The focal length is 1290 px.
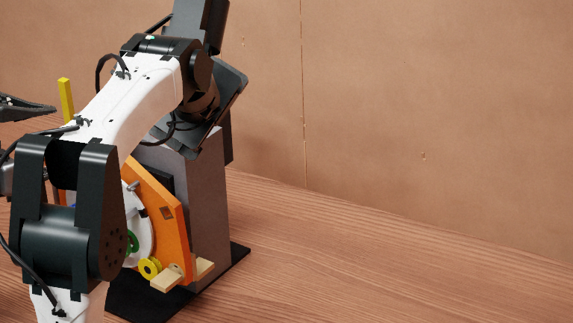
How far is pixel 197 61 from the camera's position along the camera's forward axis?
133.5 centimetres

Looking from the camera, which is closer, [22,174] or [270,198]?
[22,174]

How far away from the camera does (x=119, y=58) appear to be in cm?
127.9

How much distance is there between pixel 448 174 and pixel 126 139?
71.7 centimetres

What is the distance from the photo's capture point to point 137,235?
1.678 m

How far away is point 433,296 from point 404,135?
0.239 metres

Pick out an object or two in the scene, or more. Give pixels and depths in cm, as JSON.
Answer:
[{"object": "yellow bar", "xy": [65, 92], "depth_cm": 167.3}, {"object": "fastener", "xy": [164, 282], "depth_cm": 165.7}]

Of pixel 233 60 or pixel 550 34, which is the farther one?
pixel 233 60

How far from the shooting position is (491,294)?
1.739m

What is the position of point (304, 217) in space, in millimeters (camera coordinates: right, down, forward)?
(27, 83, 1912)

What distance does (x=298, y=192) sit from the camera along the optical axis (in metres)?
1.971

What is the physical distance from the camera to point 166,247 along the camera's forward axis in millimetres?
1668

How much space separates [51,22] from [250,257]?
0.561m

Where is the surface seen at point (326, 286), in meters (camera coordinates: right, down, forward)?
(0.055, 0.171, 1.767)

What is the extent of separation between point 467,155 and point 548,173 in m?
0.118

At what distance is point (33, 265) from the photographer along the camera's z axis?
117.5 centimetres

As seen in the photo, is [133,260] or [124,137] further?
[133,260]

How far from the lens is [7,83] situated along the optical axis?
223.3 centimetres
